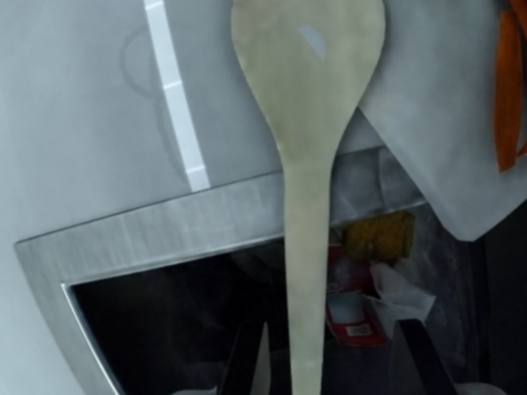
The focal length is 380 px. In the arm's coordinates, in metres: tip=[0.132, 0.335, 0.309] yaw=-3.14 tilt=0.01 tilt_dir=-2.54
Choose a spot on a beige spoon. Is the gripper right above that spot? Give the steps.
Beige spoon: at (267, 13)
Going straight down, the gripper lands at: (309, 172)
Error right in the image ≈ -0.016 m
Error up in the image ≈ 0.087 m
Image right, in the arm's axes = (cos(yaw), sin(yaw)) = (cos(-3.14), sin(-3.14)) = (-1.000, -0.002)
Image up, in the arm's axes = (-sin(yaw), cos(yaw)) = (0.002, -1.000)
Move = error right × image right + error up × image up = -0.016 × (-1.000, -0.002) + 0.087 × (0.002, -1.000) = (0.016, -0.087) m
New position = tip + move = (0.132, 0.335) + (0.016, -0.087) = (0.148, 0.248) m
Length of the move = √(0.016² + (-0.087)²) = 0.088 m
Lined up (within 0.02 m)? 0.088 ≥ 0.02, so no
